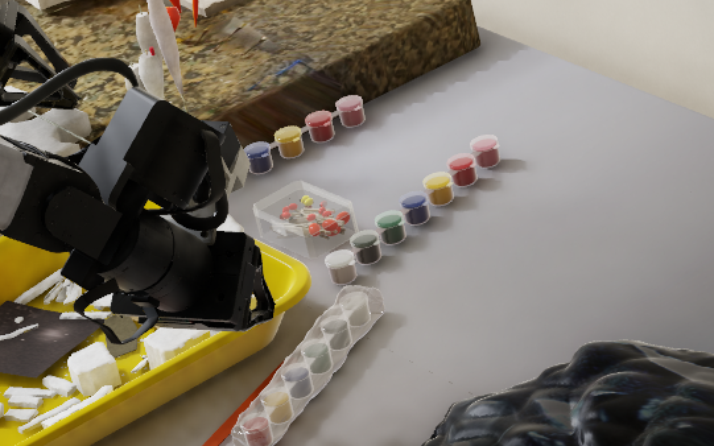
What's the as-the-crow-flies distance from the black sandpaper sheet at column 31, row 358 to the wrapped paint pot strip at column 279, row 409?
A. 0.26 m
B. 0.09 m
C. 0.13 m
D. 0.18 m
A.
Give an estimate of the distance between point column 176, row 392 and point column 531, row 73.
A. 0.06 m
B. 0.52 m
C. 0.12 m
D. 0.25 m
B.
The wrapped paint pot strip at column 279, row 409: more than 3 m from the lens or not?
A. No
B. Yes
A.
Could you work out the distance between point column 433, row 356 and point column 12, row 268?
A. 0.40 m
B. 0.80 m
A.
